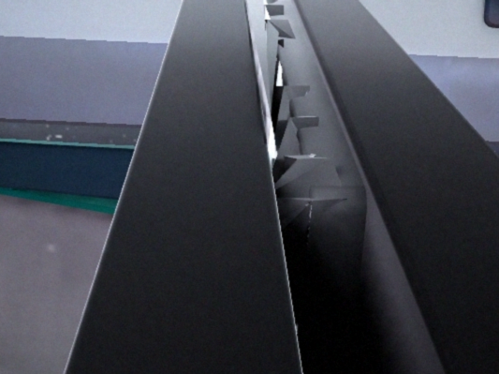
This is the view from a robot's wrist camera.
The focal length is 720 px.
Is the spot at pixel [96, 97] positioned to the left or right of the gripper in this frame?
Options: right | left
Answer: left
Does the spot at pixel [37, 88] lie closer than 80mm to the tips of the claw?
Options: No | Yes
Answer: No
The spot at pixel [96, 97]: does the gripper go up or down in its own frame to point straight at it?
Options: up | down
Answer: down
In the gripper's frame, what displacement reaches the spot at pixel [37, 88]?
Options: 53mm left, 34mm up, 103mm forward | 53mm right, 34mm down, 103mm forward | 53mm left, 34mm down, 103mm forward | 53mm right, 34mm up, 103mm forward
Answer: 53mm left, 34mm down, 103mm forward
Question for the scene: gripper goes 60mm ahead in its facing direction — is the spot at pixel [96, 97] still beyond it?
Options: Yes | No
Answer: Yes
